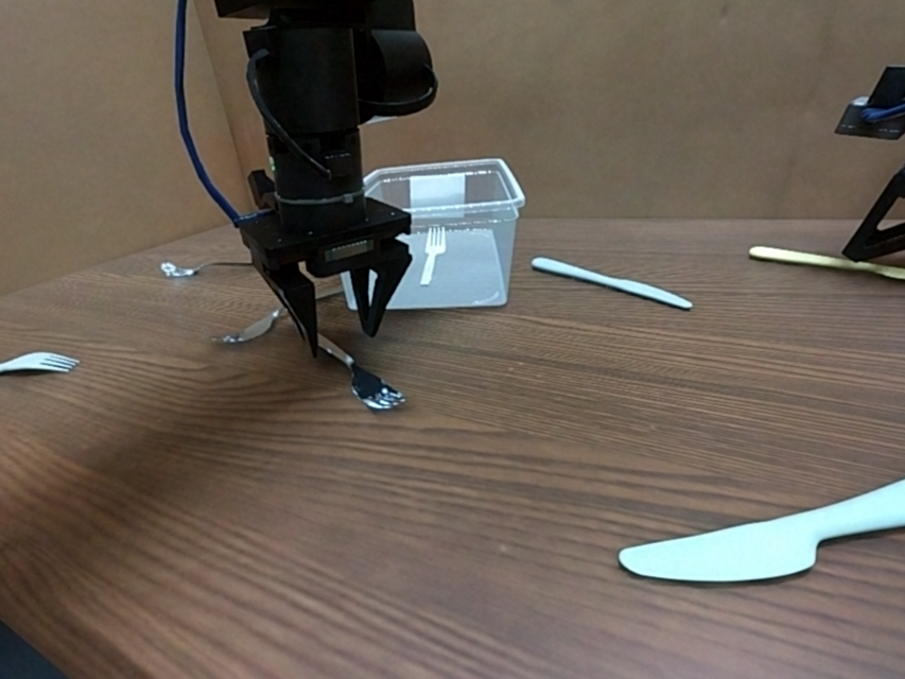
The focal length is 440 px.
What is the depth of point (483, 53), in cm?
64.3
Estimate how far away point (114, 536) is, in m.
0.224
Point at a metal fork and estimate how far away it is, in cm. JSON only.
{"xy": [366, 387], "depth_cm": 31.9}
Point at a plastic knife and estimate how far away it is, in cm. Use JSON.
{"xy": [758, 559], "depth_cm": 17.5}
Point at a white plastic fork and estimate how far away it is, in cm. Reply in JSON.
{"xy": [46, 359], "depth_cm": 39.7}
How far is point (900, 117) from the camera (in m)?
0.356
